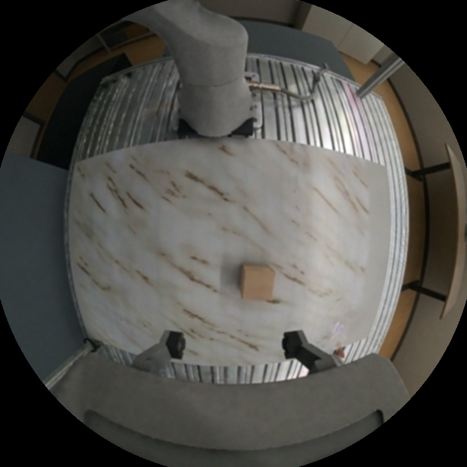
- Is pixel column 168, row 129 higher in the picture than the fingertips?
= yes
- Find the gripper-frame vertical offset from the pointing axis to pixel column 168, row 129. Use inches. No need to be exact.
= up: 11
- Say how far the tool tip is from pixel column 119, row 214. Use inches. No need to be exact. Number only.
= 15
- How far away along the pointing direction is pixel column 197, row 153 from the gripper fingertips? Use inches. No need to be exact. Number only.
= 11
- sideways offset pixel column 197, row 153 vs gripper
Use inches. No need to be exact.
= left: 3
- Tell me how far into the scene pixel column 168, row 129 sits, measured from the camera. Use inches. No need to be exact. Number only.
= 13
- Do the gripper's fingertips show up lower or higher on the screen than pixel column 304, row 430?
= higher
